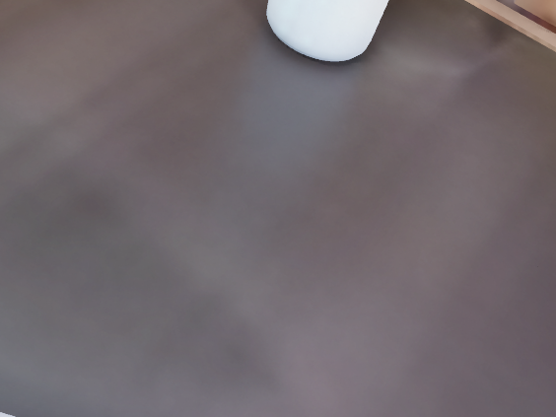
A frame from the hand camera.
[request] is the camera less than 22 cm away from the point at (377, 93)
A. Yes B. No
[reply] B.
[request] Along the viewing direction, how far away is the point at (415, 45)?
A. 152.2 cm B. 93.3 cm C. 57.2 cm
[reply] C.
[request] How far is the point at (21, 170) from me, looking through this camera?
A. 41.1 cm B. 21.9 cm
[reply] A.
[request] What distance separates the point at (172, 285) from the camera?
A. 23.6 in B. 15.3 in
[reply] B.
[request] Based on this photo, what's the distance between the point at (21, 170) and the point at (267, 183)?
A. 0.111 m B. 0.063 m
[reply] A.
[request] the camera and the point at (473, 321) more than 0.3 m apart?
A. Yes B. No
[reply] A.
